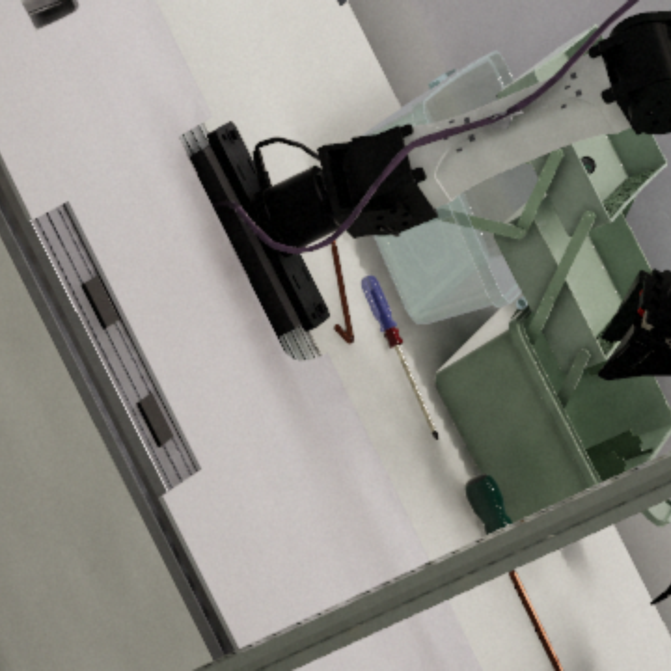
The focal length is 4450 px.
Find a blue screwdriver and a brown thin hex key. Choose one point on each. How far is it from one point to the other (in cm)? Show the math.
Blue screwdriver: at (392, 336), depth ≈ 429.4 cm
Brown thin hex key: at (343, 334), depth ≈ 417.2 cm
Offset across the image ≈ 4.8 cm
Depth offset = 429.4 - 417.2 = 12.2 cm
Distance = √(offset across the image² + depth offset²) = √(4.8² + 12.2²) = 13.1 cm
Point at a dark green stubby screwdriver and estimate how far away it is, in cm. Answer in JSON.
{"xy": [485, 502], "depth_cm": 429.8}
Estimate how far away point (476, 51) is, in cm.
478.3
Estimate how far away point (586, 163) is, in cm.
447.4
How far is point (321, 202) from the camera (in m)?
3.98
